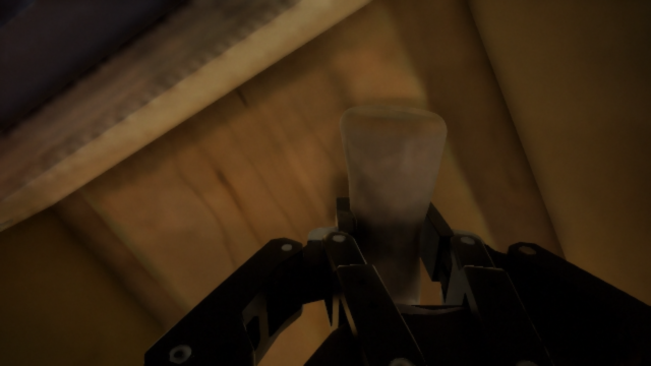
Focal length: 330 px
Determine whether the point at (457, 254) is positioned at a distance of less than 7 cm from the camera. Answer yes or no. no
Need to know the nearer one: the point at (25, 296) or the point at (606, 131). point at (606, 131)
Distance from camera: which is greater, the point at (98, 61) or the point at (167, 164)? point at (167, 164)
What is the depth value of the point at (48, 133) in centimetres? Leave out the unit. 7.6
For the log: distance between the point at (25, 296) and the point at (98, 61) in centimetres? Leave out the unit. 14.4
